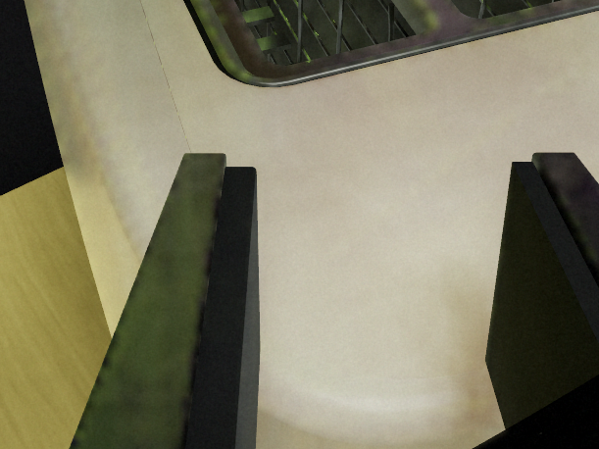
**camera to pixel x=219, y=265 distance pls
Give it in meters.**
Around 0.072 meters.

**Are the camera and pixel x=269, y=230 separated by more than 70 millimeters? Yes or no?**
Yes

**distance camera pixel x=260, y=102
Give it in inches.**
Roughly 5.6 inches from the viewpoint.

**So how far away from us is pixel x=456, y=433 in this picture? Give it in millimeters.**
Roughly 112 millimeters.

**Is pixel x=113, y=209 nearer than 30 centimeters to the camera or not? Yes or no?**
Yes

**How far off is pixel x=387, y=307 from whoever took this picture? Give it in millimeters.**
I'd say 118 millimeters.

